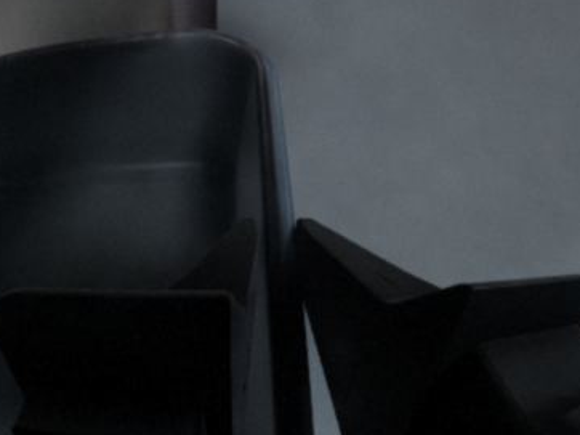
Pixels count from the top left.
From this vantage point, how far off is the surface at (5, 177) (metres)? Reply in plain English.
The camera is separated from the surface at (5, 177) by 0.198 m.
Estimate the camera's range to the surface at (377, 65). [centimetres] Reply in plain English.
The surface at (377, 65) sits 17.5 cm from the camera.
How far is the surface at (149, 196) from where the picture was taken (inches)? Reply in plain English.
The depth of the surface at (149, 196) is 8.0 in.
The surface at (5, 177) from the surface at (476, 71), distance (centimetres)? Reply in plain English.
The surface at (476, 71) lies at a distance from the surface at (5, 177) of about 27.6 cm.
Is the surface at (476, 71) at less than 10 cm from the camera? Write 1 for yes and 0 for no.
0
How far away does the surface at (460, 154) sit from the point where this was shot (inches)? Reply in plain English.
From where the picture was taken, the surface at (460, 154) is about 8.1 in away.
